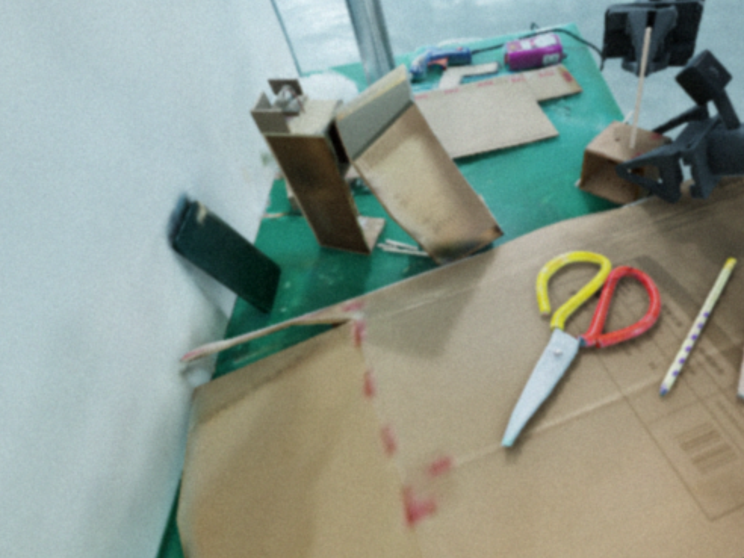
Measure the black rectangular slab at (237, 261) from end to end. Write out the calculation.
Physical size ≈ 15.2 cm
Opposite edges: (181, 222), (276, 289)
Apparent size = √((276 - 181)² + (289 - 222)²) = 116 px
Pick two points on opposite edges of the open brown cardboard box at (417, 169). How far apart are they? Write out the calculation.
Physical size ≈ 8.9 cm
Opposite edges: (375, 195), (447, 152)
Apparent size = √((447 - 375)² + (195 - 152)²) = 84 px
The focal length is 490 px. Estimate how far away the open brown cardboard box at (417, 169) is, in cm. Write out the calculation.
Distance from the camera = focal length · physical size / apparent size = 490 · 8.9 / 84 = 51.9 cm
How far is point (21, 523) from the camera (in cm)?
33.9
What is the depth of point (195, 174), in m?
0.602
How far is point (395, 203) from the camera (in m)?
0.538
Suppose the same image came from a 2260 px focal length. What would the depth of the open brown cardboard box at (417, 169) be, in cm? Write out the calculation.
Distance from the camera = focal length · physical size / apparent size = 2260 · 8.9 / 84 = 239.5 cm
